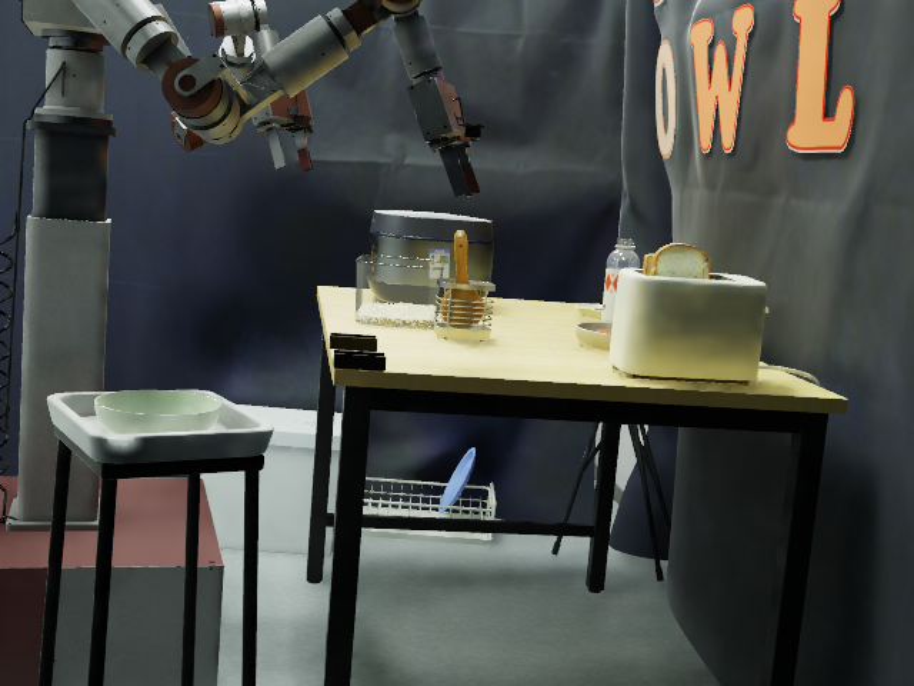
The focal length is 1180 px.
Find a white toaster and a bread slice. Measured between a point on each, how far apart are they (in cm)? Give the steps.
White toaster: pixel (727, 348), depth ≈ 183.6 cm
Bread slice: pixel (676, 259), depth ≈ 183.2 cm
Gap across the image ≈ 15.9 cm
Depth gap = 183.6 − 183.2 = 0.4 cm
Total distance = √(gap across the image² + depth gap²) = √(15.9² + 0.4²) = 15.9 cm
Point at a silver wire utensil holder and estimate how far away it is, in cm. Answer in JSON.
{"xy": [443, 332], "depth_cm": 209.7}
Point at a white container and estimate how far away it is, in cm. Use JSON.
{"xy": [80, 413], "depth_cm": 156.0}
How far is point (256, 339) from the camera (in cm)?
330.0
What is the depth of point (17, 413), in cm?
326.5
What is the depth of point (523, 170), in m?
3.28
